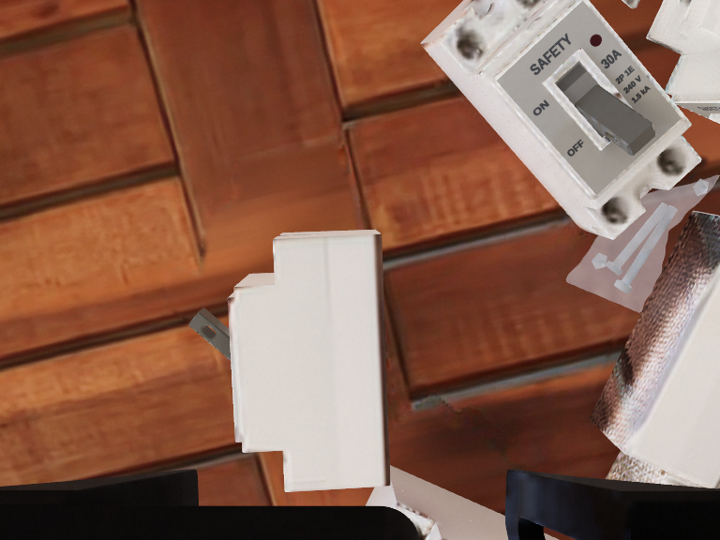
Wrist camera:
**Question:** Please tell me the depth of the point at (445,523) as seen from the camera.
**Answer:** 24.9 cm

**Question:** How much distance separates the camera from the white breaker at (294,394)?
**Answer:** 23.8 cm

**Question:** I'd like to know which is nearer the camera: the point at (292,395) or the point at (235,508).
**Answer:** the point at (235,508)

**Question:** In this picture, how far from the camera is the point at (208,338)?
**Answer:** 24.8 cm

